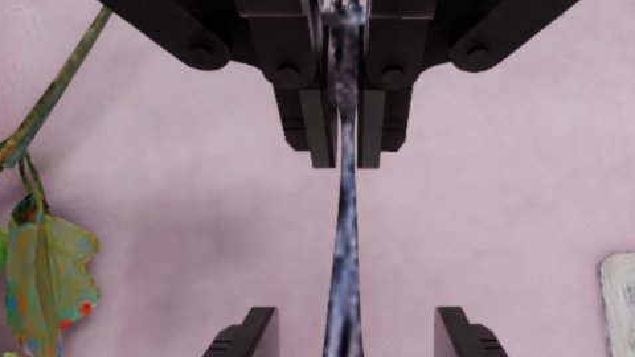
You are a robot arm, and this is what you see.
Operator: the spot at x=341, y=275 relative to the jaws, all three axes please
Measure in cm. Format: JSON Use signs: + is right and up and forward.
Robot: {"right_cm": -0.4, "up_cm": 1.6, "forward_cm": 1.1}
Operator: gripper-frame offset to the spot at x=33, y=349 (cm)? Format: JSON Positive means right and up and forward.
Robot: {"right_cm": -13.3, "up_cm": -3.4, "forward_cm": 7.4}
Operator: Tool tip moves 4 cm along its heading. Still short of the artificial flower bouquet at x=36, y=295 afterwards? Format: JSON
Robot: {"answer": true}
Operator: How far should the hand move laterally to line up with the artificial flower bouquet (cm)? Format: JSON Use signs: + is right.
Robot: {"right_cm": -13.7}
